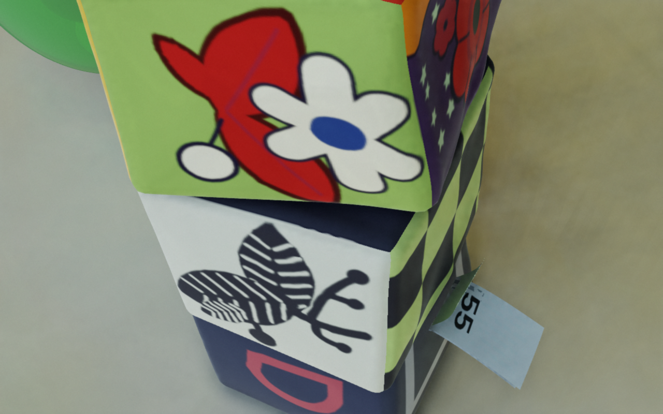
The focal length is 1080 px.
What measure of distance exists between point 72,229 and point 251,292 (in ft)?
0.641

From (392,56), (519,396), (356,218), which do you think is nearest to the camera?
(392,56)

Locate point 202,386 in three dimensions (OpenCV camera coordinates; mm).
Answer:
(-50, 70, 419)

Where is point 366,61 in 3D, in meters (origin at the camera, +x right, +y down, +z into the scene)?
(0.007, -0.028, 0.207)

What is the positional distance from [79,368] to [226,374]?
6.7 cm

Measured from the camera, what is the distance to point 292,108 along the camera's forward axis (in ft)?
0.739

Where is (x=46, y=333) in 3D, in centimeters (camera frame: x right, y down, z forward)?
(-11.6, 5.2, 44.2)

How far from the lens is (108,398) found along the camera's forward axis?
42.0cm

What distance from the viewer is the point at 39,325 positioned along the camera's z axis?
444mm

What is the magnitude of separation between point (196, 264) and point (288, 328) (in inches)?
1.31

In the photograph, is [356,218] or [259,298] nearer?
[356,218]

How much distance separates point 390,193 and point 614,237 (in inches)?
8.65

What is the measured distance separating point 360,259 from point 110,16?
0.086 m

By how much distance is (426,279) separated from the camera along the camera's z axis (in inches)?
11.92

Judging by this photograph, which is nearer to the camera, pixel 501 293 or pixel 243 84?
pixel 243 84

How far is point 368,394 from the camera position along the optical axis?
357mm

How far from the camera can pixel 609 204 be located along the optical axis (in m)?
0.452

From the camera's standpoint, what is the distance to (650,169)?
461 millimetres

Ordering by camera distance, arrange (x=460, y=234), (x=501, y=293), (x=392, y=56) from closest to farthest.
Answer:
1. (x=392, y=56)
2. (x=460, y=234)
3. (x=501, y=293)

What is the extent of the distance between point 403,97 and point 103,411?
24.8 cm

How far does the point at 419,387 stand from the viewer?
38.7 cm

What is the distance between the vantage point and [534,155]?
472mm

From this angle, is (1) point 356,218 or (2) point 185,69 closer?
(2) point 185,69
